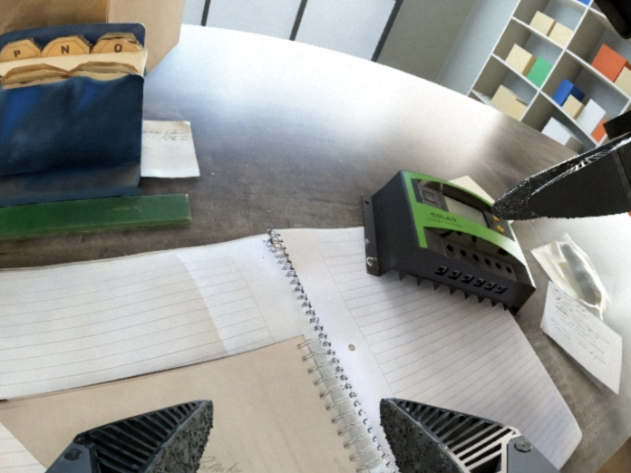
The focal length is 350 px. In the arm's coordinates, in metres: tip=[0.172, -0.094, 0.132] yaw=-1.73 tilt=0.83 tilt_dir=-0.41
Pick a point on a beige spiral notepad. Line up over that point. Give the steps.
Beige spiral notepad: pixel (275, 431)
Going straight down, the gripper lands at: (261, 434)
Error right in the image ≈ 0.007 m
Error up in the image ≈ 0.002 m
Image right, in the arm's axes = (cos(yaw), sin(yaw)) = (cos(-1.73), sin(-1.73)) = (-0.159, -0.987)
Image up, in the arm's axes = (-sin(yaw), cos(yaw)) = (0.987, -0.159)
Move = error right × image right + error up × image up = 0.007 × (-0.159, -0.987) + 0.002 × (0.987, -0.159) = (0.001, -0.007) m
New position = tip + move = (0.172, -0.094) + (0.001, -0.007) = (0.173, -0.101) m
Length of the move = √(0.001² + (-0.007)²) = 0.007 m
Already lined up (within 0.02 m)? 0.007 < 0.02, so yes
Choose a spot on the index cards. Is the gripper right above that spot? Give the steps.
Index cards: pixel (25, 62)
Going straight down, the gripper lands at: (261, 434)
Error right in the image ≈ -0.251 m
Error up in the image ≈ 0.245 m
Image right, in the arm's axes = (cos(yaw), sin(yaw)) = (cos(-1.73), sin(-1.73)) = (-0.159, -0.987)
Image up, in the arm's axes = (-sin(yaw), cos(yaw)) = (0.987, -0.159)
Move = error right × image right + error up × image up = -0.251 × (-0.159, -0.987) + 0.245 × (0.987, -0.159) = (0.282, 0.209) m
New position = tip + move = (0.172, -0.094) + (0.282, 0.209) = (0.454, 0.115) m
Length of the move = √(0.282² + 0.209²) = 0.351 m
Lined up (within 0.02 m)? 0.351 ≥ 0.02, so no
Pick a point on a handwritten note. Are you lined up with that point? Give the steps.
Handwritten note: pixel (575, 321)
Going straight down, the gripper lands at: (261, 434)
Error right in the image ≈ 0.393 m
Error up in the image ≈ 0.114 m
Image right, in the arm's axes = (cos(yaw), sin(yaw)) = (cos(-1.73), sin(-1.73)) = (-0.159, -0.987)
Image up, in the arm's axes = (-sin(yaw), cos(yaw)) = (0.987, -0.159)
Move = error right × image right + error up × image up = 0.393 × (-0.159, -0.987) + 0.114 × (0.987, -0.159) = (0.050, -0.406) m
New position = tip + move = (0.172, -0.094) + (0.050, -0.406) = (0.222, -0.500) m
Length of the move = √(0.050² + (-0.406)²) = 0.409 m
Lined up (within 0.02 m)? 0.409 ≥ 0.02, so no
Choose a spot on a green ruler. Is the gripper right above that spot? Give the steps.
Green ruler: pixel (94, 219)
Going straight down, the gripper lands at: (261, 434)
Error right in the image ≈ -0.138 m
Error up in the image ≈ 0.145 m
Image right, in the arm's axes = (cos(yaw), sin(yaw)) = (cos(-1.73), sin(-1.73)) = (-0.159, -0.987)
Image up, in the arm's axes = (-sin(yaw), cos(yaw)) = (0.987, -0.159)
Move = error right × image right + error up × image up = -0.138 × (-0.159, -0.987) + 0.145 × (0.987, -0.159) = (0.165, 0.113) m
New position = tip + move = (0.172, -0.094) + (0.165, 0.113) = (0.337, 0.019) m
Length of the move = √(0.165² + 0.113²) = 0.200 m
Lined up (within 0.02 m)? 0.200 ≥ 0.02, so no
